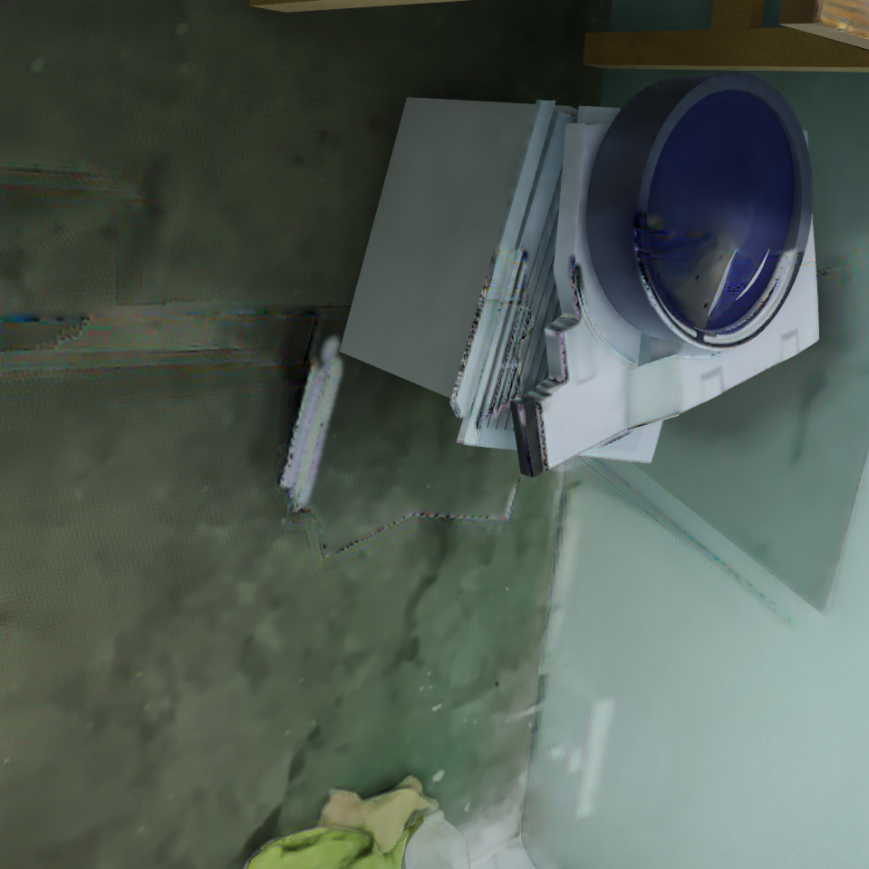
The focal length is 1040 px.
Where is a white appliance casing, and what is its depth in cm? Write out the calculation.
Location: (598, 313)
Edge pixels: (652, 84), (666, 419)
Size in the image = √((666 - 652)² + (419 - 84)²) = 335 px
True size ≈ 31.2 cm
Depth = focal length · true size / size in the image = 1040 · 31.2 / 335 = 96.9 cm
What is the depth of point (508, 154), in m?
1.060
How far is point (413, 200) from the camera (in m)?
1.173
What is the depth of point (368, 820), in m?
1.436
